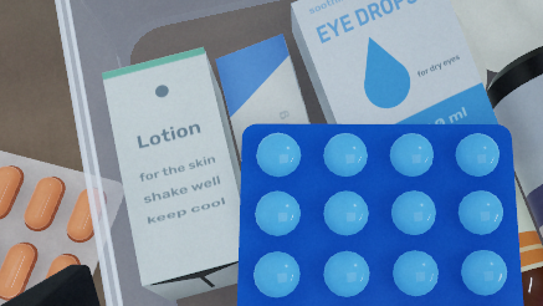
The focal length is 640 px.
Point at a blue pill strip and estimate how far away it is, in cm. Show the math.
Location: (439, 207)
Endpoints: (238, 249), (519, 249)
Apparent size = 519 - 238 = 281 px
Actual size ≈ 7.4 cm
Depth = focal length · actual size / apparent size = 640 · 7.4 / 281 = 16.9 cm
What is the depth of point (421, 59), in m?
0.178
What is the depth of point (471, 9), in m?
0.204
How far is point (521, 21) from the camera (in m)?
0.200
